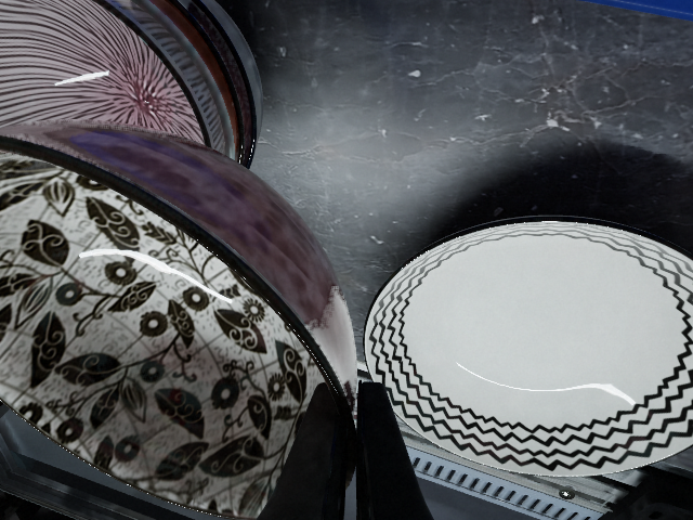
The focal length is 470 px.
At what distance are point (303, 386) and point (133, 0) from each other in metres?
0.142

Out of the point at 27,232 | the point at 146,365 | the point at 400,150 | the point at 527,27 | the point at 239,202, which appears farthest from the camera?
the point at 400,150

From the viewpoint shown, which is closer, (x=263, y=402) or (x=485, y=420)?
(x=263, y=402)

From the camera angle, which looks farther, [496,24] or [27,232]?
[496,24]

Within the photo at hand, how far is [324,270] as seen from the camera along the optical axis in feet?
0.314

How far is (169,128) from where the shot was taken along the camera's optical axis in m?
0.223

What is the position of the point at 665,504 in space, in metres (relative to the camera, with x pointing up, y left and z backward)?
(-0.173, -0.226, -0.331)

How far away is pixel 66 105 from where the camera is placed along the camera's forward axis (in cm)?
21.9

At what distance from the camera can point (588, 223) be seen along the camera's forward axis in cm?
21.1

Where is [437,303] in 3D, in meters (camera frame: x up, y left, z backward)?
(-0.028, -0.059, -0.303)

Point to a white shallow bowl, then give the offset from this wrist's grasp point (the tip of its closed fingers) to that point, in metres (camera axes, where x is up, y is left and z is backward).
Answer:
(561,397), offset (-0.063, -0.147, -0.221)

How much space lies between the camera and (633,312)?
271mm

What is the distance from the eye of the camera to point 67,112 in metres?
0.220

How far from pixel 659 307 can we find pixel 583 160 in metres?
0.095

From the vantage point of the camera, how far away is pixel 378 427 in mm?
82

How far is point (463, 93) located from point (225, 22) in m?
0.117

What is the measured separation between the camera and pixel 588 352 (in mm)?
298

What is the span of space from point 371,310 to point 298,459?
20.3 cm
